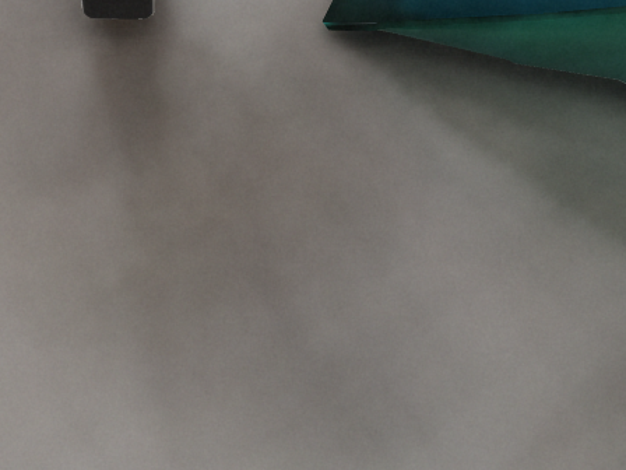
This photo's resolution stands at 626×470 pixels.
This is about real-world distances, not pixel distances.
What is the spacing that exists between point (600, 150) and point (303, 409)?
5.00 inches

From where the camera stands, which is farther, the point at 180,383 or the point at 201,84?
the point at 201,84

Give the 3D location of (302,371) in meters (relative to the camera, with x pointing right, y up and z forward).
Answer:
(-0.003, -0.037, 0.311)

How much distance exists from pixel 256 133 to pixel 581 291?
106 millimetres

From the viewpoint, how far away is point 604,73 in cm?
36.0

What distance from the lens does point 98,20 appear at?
1.196ft

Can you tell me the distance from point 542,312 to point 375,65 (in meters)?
0.096

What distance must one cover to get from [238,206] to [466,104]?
81 millimetres

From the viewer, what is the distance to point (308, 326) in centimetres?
31.8

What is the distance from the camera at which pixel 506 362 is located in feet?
1.046

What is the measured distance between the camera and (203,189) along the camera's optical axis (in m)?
0.337

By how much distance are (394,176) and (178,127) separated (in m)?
0.067

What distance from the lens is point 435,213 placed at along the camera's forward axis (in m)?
0.341

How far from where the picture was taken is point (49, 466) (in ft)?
0.955

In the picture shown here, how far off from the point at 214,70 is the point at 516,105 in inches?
3.74

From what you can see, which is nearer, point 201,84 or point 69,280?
point 69,280

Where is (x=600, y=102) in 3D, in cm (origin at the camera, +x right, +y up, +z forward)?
(9.0, 4.2, 36.7)

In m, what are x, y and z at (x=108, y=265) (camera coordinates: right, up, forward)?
(-0.057, -0.008, 0.321)

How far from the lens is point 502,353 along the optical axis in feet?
1.050

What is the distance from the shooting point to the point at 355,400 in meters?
0.309
